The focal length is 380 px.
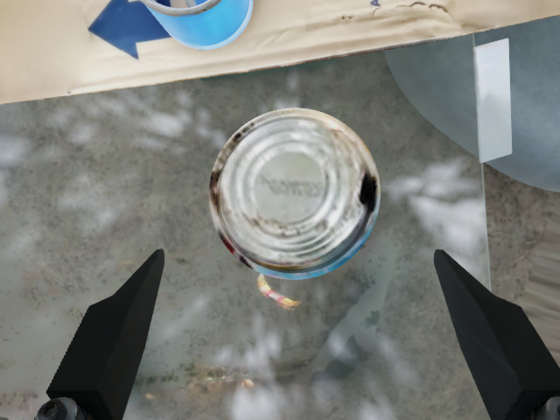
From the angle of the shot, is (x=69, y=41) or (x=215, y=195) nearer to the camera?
(x=215, y=195)

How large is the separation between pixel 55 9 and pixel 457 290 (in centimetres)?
30.2

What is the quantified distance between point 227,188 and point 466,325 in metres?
0.111

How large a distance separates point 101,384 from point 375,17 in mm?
267

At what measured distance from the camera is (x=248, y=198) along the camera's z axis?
0.587 ft

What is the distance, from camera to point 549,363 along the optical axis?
98 millimetres

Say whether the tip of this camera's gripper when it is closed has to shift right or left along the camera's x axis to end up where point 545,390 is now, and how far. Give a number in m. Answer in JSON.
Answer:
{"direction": "right", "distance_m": 0.057}

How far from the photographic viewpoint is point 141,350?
121 mm

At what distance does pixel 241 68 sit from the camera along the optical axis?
267 mm

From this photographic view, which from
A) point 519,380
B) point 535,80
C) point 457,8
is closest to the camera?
point 519,380

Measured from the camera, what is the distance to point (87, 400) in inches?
3.72

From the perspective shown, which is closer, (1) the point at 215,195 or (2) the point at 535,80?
(1) the point at 215,195

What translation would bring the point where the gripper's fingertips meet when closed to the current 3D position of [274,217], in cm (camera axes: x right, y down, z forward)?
(-1.0, -0.5, 2.4)

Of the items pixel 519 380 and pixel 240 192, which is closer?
pixel 519 380

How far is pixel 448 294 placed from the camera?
0.440 ft

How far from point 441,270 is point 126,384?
0.111m

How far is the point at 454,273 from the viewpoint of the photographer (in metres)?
0.129

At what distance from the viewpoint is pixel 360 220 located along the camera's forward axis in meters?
0.180

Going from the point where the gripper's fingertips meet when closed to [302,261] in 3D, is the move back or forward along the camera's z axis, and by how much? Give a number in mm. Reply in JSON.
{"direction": "forward", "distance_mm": 26}

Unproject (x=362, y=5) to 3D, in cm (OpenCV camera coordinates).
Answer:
(5.7, -14.0, 26.3)

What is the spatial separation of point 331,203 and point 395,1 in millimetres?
172

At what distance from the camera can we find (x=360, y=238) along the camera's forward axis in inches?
7.00

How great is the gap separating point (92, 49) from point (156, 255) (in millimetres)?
199

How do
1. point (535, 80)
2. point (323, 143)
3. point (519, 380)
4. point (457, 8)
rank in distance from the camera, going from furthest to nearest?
point (535, 80) > point (457, 8) > point (323, 143) > point (519, 380)

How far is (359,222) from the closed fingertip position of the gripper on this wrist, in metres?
0.039

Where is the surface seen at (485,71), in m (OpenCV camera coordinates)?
(0.150, -0.101, 0.281)

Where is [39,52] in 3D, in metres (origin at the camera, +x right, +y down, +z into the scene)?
(-0.167, -0.109, 0.267)
